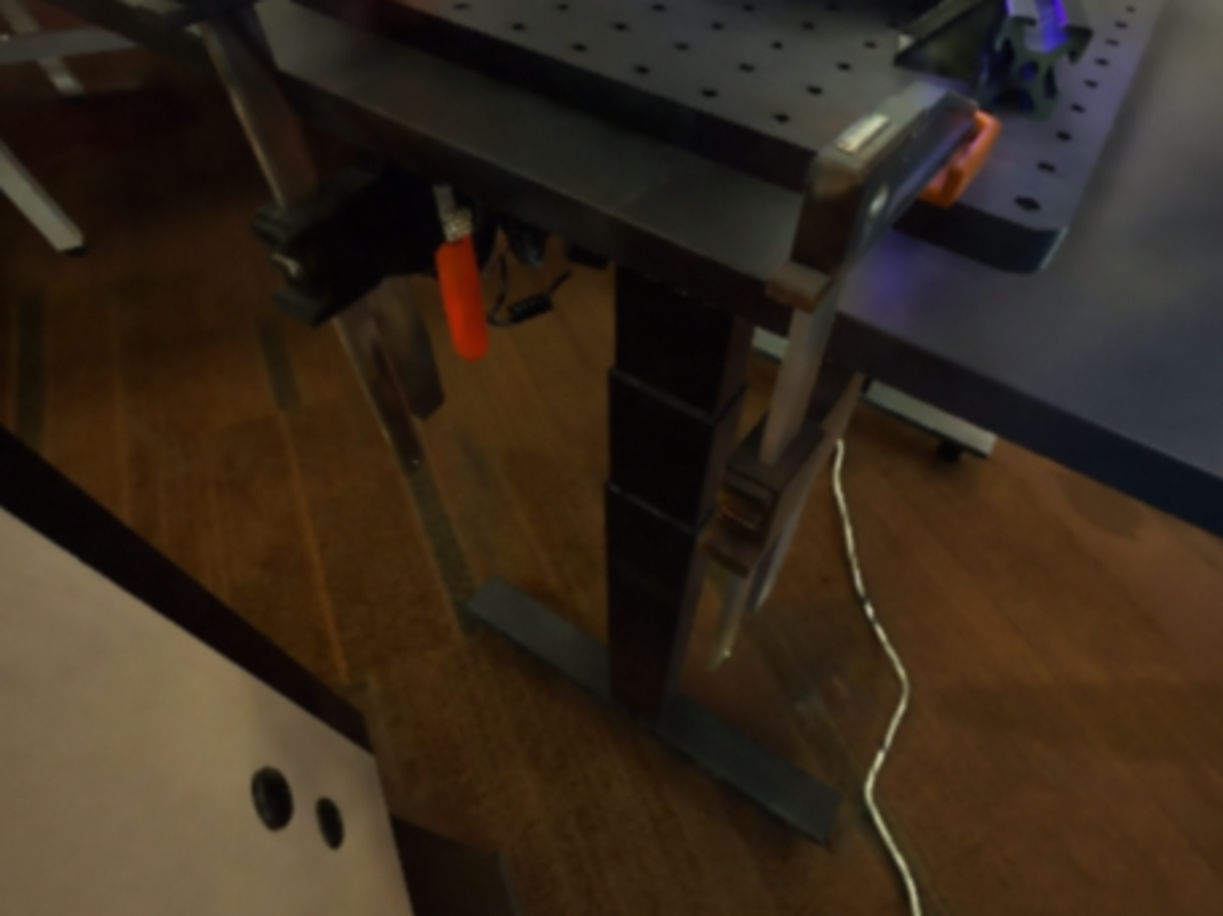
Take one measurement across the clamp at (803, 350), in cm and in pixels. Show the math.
True size ≈ 13.6 cm
Opposite edges: (701, 554), (936, 85)
Size in pixels = √((936 − 701)² + (554 − 85)²) = 525 px
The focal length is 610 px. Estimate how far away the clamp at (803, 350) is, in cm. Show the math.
Distance = focal length × true size / size in pixels = 610 × 13.6 / 525 = 15.8 cm
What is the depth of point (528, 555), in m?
1.042
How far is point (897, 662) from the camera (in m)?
0.977
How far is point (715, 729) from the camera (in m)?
0.850
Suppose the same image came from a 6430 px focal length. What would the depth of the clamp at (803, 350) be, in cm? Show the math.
Distance = focal length × true size / size in pixels = 6430 × 13.6 / 525 = 166.6 cm
